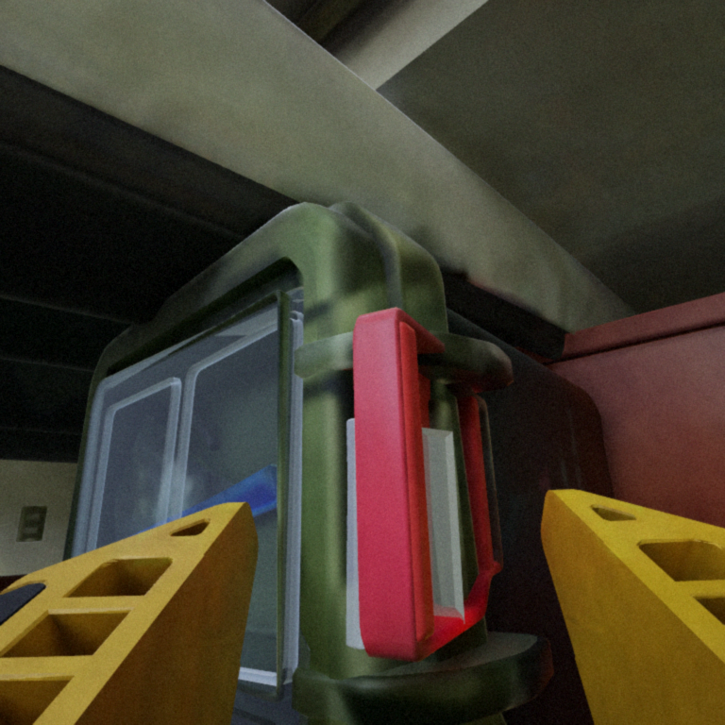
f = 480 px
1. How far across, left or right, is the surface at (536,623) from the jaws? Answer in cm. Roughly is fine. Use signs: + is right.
4
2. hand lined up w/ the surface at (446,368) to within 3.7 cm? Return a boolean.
True
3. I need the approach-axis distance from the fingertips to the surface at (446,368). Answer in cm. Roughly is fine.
2
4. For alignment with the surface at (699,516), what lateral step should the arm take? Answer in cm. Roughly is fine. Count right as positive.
14
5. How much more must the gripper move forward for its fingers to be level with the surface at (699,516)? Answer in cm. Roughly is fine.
8
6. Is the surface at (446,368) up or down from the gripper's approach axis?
up
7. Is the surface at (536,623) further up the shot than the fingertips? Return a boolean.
False
